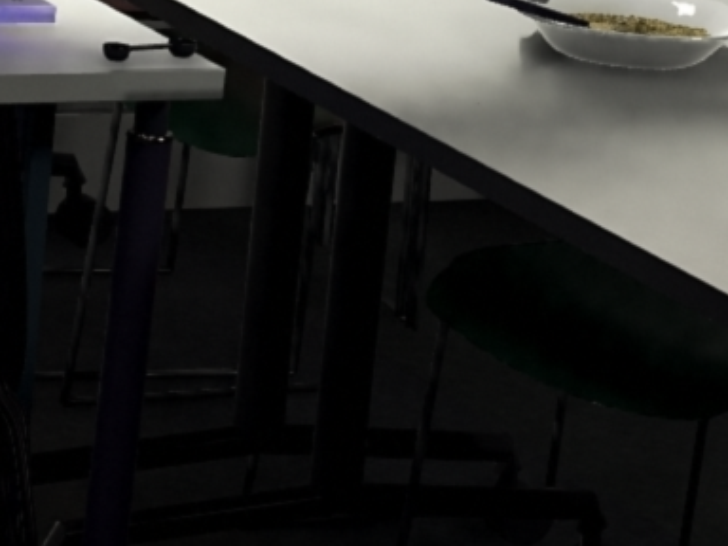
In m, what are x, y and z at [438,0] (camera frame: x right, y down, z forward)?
(0.069, -0.250, 4.252)

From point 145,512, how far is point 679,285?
4.460 ft

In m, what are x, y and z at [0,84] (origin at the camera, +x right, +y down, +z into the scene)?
(-0.291, -0.151, 3.710)

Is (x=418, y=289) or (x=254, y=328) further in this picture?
(x=418, y=289)

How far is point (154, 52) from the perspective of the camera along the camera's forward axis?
3.84 metres

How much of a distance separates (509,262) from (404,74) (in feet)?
1.93

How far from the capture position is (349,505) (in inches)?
186.30

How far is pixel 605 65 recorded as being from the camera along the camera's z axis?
404.9cm

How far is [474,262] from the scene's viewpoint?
4.49 metres

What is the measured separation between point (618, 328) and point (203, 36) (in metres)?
0.53

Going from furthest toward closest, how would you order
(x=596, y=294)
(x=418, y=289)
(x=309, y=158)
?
(x=418, y=289) > (x=309, y=158) > (x=596, y=294)

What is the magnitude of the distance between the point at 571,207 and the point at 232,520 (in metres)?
1.22

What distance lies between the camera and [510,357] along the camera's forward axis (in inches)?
171.40

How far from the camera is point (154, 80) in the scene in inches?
148.58

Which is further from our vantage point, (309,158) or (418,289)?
(418,289)

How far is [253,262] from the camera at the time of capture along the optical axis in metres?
4.86

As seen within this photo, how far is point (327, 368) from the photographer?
4.70 m
